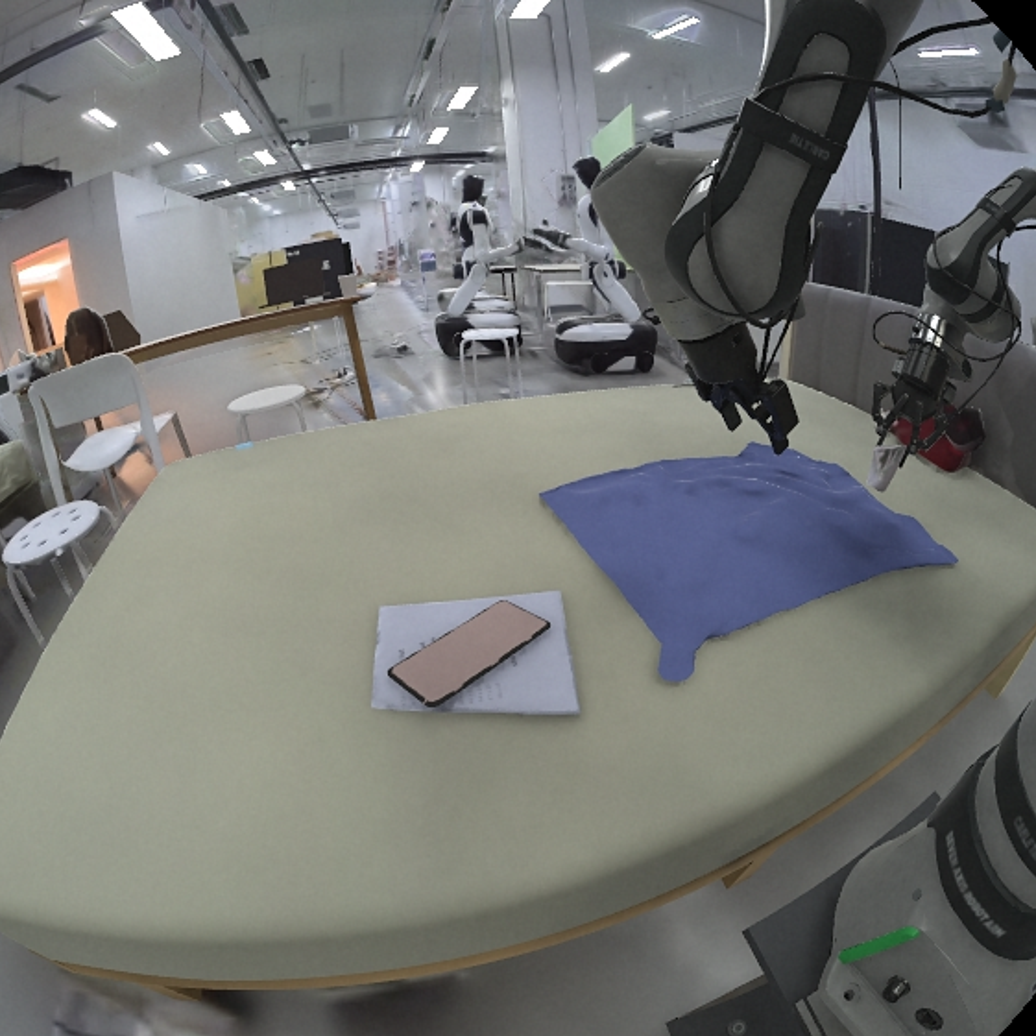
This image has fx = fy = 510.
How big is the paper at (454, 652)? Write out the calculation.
Real span ≈ 20.8 cm
Endpoints: (375, 652), (570, 652)
Span in pixels = 570 - 375 = 195 px
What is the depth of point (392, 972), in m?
0.385
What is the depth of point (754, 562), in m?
0.616
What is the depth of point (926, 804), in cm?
26.1
